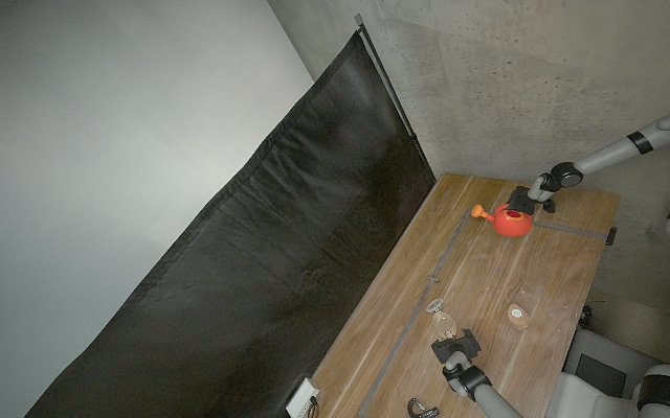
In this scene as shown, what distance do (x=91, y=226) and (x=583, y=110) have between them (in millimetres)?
1955

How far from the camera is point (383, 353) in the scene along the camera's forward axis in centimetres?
104.8

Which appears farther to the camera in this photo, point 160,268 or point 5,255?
point 5,255

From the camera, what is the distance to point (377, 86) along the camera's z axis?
110.3cm

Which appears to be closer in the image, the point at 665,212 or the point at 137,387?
the point at 137,387

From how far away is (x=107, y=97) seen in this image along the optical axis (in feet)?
3.324

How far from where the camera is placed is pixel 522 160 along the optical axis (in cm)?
113.2

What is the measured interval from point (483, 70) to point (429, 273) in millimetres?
867

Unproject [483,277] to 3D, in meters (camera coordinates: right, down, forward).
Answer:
(0.620, 0.287, 1.039)

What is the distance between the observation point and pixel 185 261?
0.695m

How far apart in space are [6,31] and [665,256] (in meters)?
2.653

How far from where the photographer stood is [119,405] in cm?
63.9

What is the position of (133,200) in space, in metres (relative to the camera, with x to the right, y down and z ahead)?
(-0.926, -0.041, 1.140)

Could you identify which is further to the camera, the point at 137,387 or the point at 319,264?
the point at 319,264

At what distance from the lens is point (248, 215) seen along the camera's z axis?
0.801 m

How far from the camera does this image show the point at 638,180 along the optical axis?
2.992 ft

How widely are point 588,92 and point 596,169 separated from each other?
28.7 centimetres

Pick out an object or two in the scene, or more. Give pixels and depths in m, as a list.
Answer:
- red watering can (523,223): 1.003 m
- clear container (441,325): 1.002 m
- white power outlet box (307,393): 1.057 m
- black hand grip exerciser (412,400): 0.887 m
- black curtain (293,268): 0.979 m
